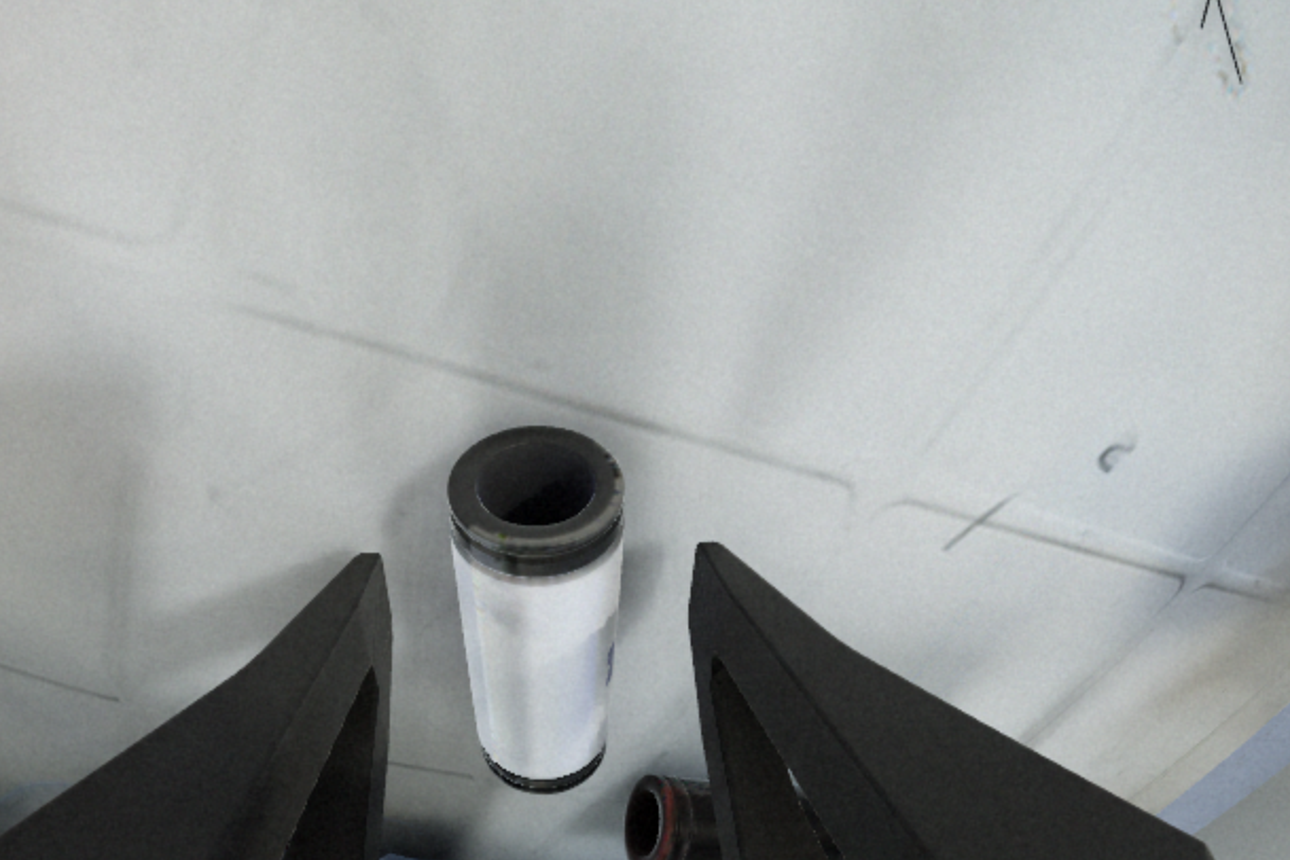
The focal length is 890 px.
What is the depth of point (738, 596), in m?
0.091
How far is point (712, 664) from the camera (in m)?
0.102
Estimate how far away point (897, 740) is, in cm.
6.1
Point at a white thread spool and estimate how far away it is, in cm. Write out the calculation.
Position in the image: (534, 695)
Edge pixels: (459, 610), (618, 610)
Size in the image = 618 − 459 = 159 px
True size ≈ 1.9 cm
Depth = focal length × true size / size in the image = 890 × 1.9 / 159 = 10.6 cm
